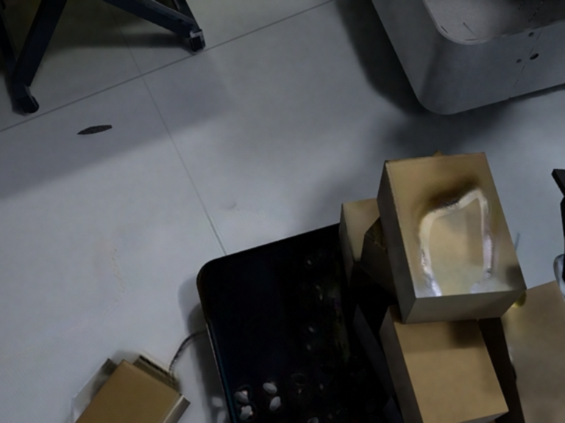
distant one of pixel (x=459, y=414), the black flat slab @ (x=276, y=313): The black flat slab @ (x=276, y=313)
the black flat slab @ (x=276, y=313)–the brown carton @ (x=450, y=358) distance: 31 cm
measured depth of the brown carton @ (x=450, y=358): 68 cm
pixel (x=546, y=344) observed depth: 69 cm
